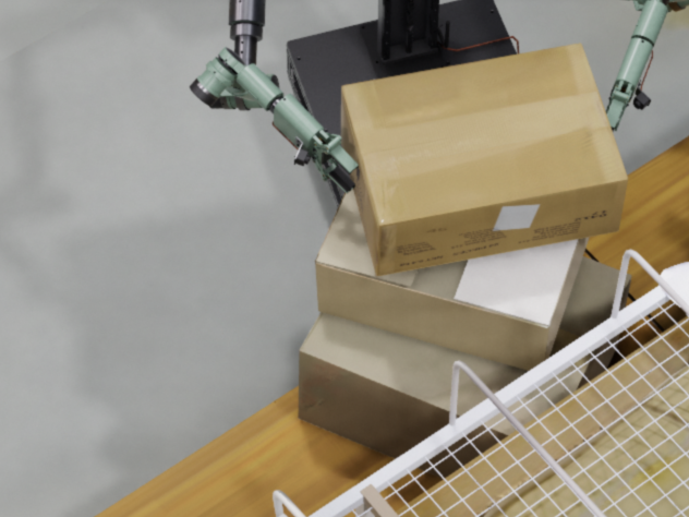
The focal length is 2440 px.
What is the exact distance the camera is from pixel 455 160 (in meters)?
4.426

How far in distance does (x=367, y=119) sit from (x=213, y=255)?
1.655 meters

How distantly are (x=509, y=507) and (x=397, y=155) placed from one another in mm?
694

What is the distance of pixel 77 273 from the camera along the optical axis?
6.043 meters

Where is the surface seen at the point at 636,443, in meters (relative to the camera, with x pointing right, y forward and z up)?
(0.501, 4.185, -0.317)

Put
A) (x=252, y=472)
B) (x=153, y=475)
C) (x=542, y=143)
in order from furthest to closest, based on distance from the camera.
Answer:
1. (x=153, y=475)
2. (x=252, y=472)
3. (x=542, y=143)

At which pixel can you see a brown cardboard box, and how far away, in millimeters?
(494, 192), 4389 millimeters

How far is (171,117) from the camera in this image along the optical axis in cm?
630.6

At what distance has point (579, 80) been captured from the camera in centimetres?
452.5

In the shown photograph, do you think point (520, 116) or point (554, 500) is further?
point (520, 116)

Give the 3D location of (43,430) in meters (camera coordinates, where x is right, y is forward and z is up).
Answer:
(-0.717, 5.800, -0.408)

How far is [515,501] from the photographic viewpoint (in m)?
4.179

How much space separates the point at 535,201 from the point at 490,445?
1.680 ft

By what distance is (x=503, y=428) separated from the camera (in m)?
4.565

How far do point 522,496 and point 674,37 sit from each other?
254.0 cm

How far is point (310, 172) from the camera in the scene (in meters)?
6.209

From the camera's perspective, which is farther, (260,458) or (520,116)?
(260,458)

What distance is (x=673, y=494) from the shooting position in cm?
408.7
